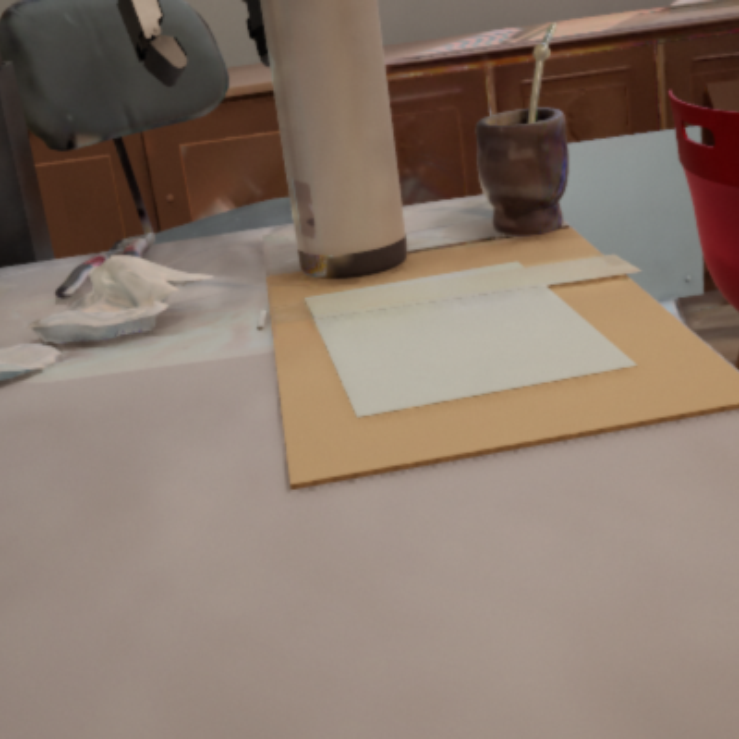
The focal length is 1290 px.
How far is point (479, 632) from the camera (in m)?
0.487
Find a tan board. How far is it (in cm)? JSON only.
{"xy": [699, 374], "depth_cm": 70.0}
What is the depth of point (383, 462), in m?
0.639
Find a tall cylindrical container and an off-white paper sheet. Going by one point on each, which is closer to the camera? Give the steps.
Tall cylindrical container: at (307, 54), depth ~ 90.9 cm
Off-white paper sheet: at (416, 346), depth ~ 79.7 cm
Depths: 79.7 < 90.9
Closer to the camera: off-white paper sheet
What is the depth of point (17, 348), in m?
0.884
